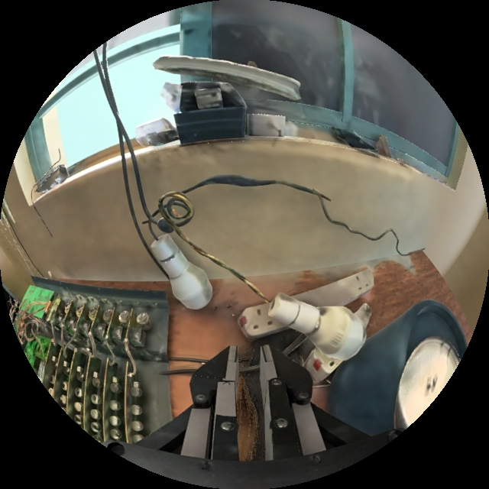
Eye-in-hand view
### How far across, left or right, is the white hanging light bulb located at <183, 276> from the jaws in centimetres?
8.9cm to the left.

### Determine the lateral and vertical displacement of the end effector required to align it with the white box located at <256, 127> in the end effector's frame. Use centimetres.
1.1cm to the right and 22.6cm up.

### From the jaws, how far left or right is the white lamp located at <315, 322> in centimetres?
8.0cm to the right.

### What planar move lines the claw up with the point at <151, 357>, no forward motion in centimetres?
14.4cm to the left and 8.2cm down.

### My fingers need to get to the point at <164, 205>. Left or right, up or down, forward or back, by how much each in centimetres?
8.9cm to the left, 12.8cm up and 5.8cm forward.

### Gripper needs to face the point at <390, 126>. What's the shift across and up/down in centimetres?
28.3cm to the right and 31.8cm up.

